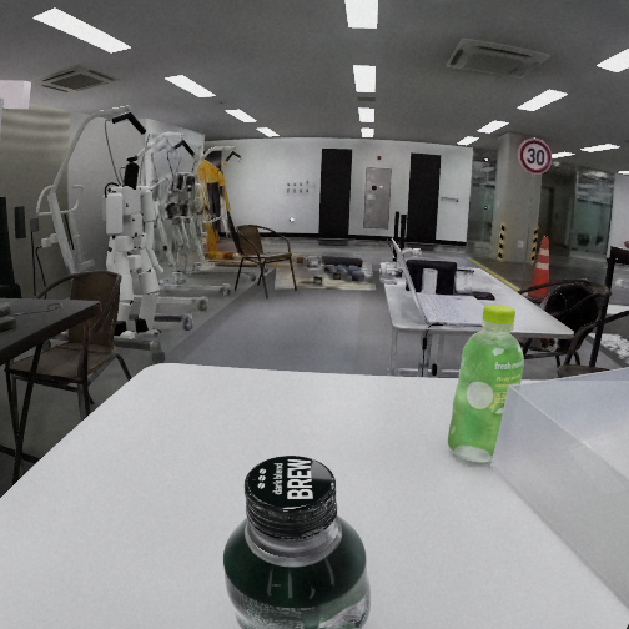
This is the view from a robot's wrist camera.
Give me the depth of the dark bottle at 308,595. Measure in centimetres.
13.8 centimetres.
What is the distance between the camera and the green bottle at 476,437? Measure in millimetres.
353 millimetres.
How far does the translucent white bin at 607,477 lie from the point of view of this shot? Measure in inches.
8.1 inches.
